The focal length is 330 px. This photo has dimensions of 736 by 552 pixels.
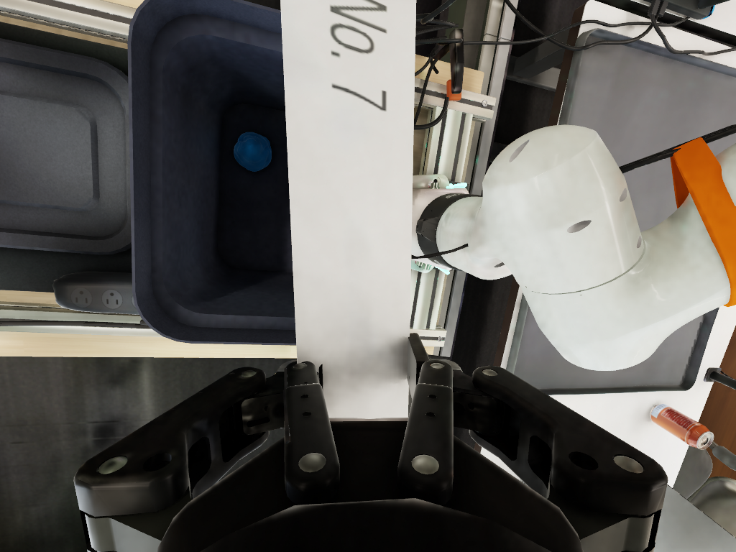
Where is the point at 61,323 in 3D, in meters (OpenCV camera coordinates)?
(-0.483, 0.075, 0.521)

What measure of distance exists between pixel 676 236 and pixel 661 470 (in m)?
0.29

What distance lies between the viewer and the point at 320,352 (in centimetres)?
13.4

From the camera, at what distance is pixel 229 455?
112 millimetres

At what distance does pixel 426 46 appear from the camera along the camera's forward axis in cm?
129.0

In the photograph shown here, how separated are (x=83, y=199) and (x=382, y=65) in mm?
586

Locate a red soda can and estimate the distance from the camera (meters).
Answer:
(697,430), 0.863 meters

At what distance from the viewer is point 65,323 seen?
1.713 ft

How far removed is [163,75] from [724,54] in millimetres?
1129

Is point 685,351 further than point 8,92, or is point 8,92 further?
point 685,351

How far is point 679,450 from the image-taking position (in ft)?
3.44

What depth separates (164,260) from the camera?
420 millimetres

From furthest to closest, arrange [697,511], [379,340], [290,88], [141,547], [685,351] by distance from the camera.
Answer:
[685,351] > [697,511] > [379,340] > [290,88] > [141,547]

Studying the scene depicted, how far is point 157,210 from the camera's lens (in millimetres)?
398

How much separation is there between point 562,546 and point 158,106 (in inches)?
18.92

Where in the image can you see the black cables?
[658,31]

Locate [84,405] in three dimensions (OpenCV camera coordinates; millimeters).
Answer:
(-1134, 519, 1321)

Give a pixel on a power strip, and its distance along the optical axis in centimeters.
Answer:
[108, 292], 50.7 centimeters

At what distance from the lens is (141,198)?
371mm

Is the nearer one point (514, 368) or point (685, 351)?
point (514, 368)
